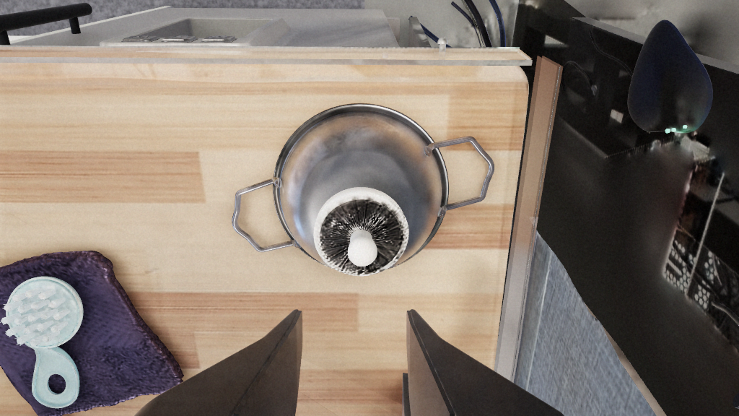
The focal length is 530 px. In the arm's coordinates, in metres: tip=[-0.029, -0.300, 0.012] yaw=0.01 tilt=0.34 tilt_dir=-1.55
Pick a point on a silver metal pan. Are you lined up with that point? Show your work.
Silver metal pan: pixel (323, 169)
Spot straight below the gripper: (358, 219)
Offset right in the image ≈ -0.018 m
Offset up in the image ≈ 0.015 m
Image right, in the arm's axes = (cos(yaw), sin(yaw)) = (cos(0.01), sin(0.01)) = (1.000, 0.010)
Image up, in the arm's axes = (-sin(yaw), cos(yaw)) = (-0.010, 1.000)
Move = offset right · image right + offset up · image up = -0.018 · (1.000, 0.010) + 0.015 · (-0.010, 1.000) = (-0.018, 0.015) m
Target = tip + move = (-0.029, -0.300) + (-0.018, 0.015) = (-0.047, -0.285) m
Distance to move = √((-0.018)² + 0.015²) = 0.023 m
Lined up (within 0.02 m)? 0.023 ≥ 0.02, so no
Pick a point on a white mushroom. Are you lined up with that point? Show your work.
White mushroom: pixel (379, 236)
Spot straight below the gripper: (358, 219)
Offset right in the image ≈ 0.010 m
Offset up in the image ≈ -0.009 m
Image right, in the arm's axes = (cos(yaw), sin(yaw)) = (cos(0.01), sin(0.01)) = (1.000, 0.010)
Image up, in the arm's axes = (-sin(yaw), cos(yaw)) = (-0.010, 1.000)
Move = offset right · image right + offset up · image up = 0.010 · (1.000, 0.010) + (-0.009) · (-0.010, 1.000) = (0.010, -0.009) m
Target = tip + move = (-0.029, -0.300) + (0.010, -0.009) = (-0.019, -0.309) m
Distance to move = √(0.010² + (-0.009)²) = 0.013 m
Lined up (within 0.02 m)? 0.013 < 0.02, so yes
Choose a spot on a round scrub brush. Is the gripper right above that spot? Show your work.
Round scrub brush: pixel (47, 313)
Spot straight below the gripper: (358, 219)
Offset right in the image ≈ -0.173 m
Offset up in the image ≈ -0.067 m
Image right, in the arm's axes = (cos(yaw), sin(yaw)) = (cos(0.01), sin(0.01)) = (1.000, 0.010)
Image up, in the arm's axes = (-sin(yaw), cos(yaw)) = (-0.010, 1.000)
Move = offset right · image right + offset up · image up = -0.173 · (1.000, 0.010) + (-0.067) · (-0.010, 1.000) = (-0.172, -0.069) m
Target = tip + move = (-0.029, -0.300) + (-0.172, -0.069) = (-0.201, -0.369) m
Distance to move = √((-0.172)² + (-0.069)²) = 0.185 m
Lined up (within 0.02 m)? 0.185 ≥ 0.02, so no
